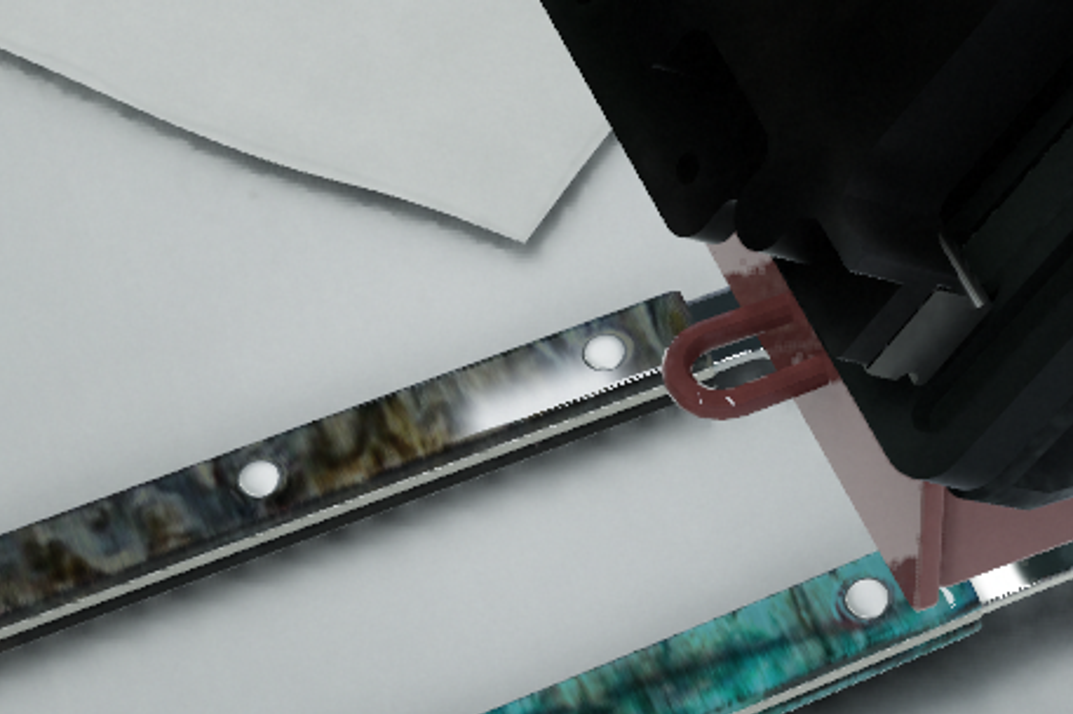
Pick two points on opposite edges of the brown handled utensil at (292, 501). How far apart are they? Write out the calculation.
Physical size ≈ 1.4 cm
Opposite edges: (268, 437), (306, 539)
Size in the image = √((306 - 268)² + (539 - 437)²) = 109 px
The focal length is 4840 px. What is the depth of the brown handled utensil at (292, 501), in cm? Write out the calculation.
Distance from the camera = focal length · physical size / size in the image = 4840 · 1.4 / 109 = 62.2 cm
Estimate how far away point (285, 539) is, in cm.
60.8
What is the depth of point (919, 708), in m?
0.59
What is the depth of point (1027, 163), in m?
0.36
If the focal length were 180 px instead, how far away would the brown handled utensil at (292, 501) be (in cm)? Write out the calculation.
Distance from the camera = focal length · physical size / size in the image = 180 · 1.4 / 109 = 2.3 cm
